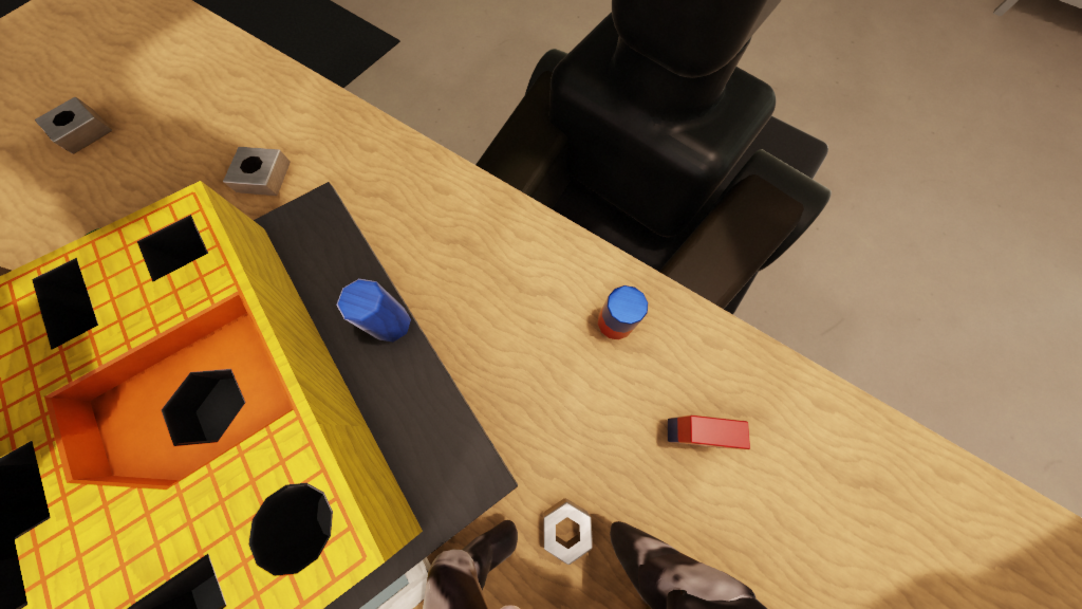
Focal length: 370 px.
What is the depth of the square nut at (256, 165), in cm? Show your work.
Real size ≈ 3.0 cm
Edge pixels: (254, 194), (258, 148)
Size in the image = √((258 - 254)² + (194 - 148)²) = 46 px
Distance from the camera = focal length × real size / size in the image = 370 × 3.0 / 46 = 24.1 cm
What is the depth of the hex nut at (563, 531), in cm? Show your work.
Real size ≈ 2.2 cm
Edge pixels: (543, 531), (591, 531)
Size in the image = 591 - 543 = 48 px
Distance from the camera = focal length × real size / size in the image = 370 × 2.2 / 48 = 17.0 cm
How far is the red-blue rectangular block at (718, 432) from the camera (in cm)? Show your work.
Real size ≈ 3.8 cm
Edge pixels: (667, 427), (749, 436)
Size in the image = √((749 - 667)² + (436 - 427)²) = 82 px
Distance from the camera = focal length × real size / size in the image = 370 × 3.8 / 82 = 17.1 cm
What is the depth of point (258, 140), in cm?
25.5
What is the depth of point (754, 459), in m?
0.189
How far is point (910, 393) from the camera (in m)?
0.946
